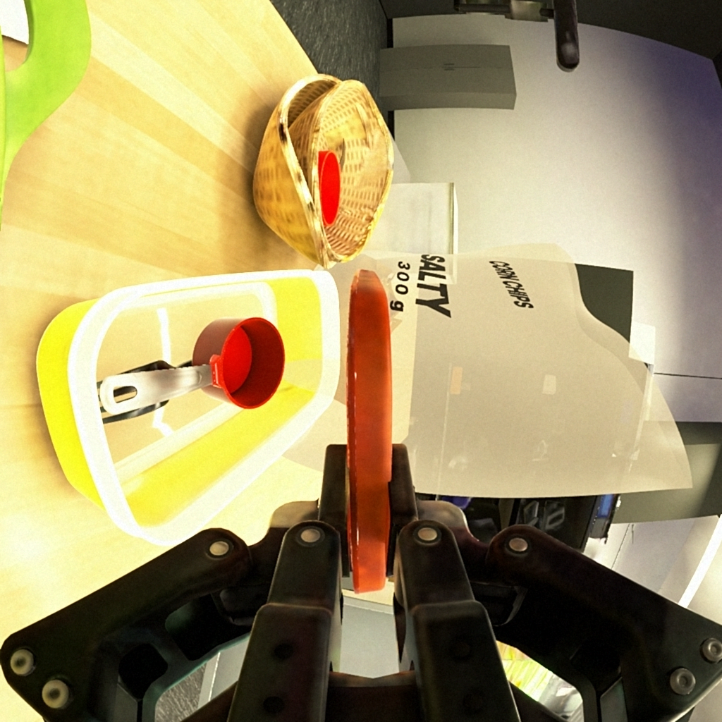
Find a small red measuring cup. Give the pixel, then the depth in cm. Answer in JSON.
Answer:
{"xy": [231, 350], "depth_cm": 25.3}

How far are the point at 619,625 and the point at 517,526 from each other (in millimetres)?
32

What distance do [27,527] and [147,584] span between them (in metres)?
0.142

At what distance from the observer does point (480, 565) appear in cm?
6.5

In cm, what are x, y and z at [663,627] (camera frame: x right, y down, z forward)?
(5.2, 4.6, 3.5)

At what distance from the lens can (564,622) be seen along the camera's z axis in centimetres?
5.7

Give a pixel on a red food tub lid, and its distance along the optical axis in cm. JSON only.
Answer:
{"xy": [368, 564], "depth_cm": 10.0}

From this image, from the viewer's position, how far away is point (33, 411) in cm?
12.3

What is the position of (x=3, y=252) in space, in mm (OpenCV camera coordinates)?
(-156, -47, 100)

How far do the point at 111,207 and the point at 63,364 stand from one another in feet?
0.334

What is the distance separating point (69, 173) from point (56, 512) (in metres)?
0.171

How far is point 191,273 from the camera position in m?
0.229

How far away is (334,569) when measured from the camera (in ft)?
0.199

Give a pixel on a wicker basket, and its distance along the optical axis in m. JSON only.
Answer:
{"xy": [280, 163], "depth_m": 0.235}

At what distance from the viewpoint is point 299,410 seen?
0.295 metres

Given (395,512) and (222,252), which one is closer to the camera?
(395,512)

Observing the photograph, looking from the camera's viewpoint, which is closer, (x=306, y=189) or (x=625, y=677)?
(x=625, y=677)

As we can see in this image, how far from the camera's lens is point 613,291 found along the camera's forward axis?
1.202 metres

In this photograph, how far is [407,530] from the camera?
70 mm

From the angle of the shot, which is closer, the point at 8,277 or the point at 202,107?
the point at 8,277
